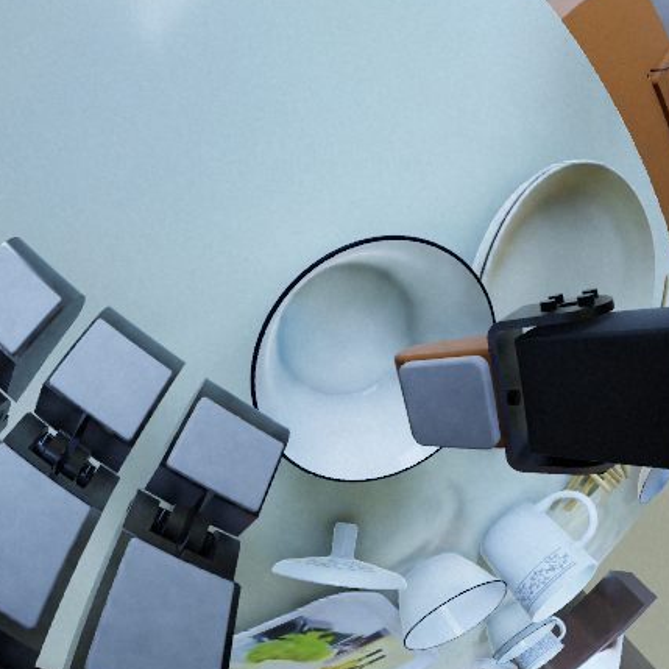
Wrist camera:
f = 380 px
Estimate how far from the lens the spot at pixel [437, 251] is.
1: 0.26 m 2: 0.14 m
2
How far is the white mug lid at [332, 569] from where the picture was taken?
1: 0.07 m 2: 0.04 m 3: 0.20 m 4: 0.12 m
3
Work out how far the white mug lid at [332, 569] is from the white bowl at [446, 579].
1: 0.05 m 2: 0.14 m 3: 0.24 m 4: 0.09 m
2
How far is the white bowl at [446, 579] from me, looking through this camera?
1: 0.27 m 2: 0.66 m 3: 0.43 m
1
Depth to the spot at pixel [205, 326], please.
1: 0.11 m 2: 0.18 m 3: 0.29 m
2
How far apart are the spot at pixel [272, 501] and the spot at pixel [429, 38] in real space, point to point?
1: 0.16 m 2: 0.29 m 3: 0.05 m 4: 0.09 m
2
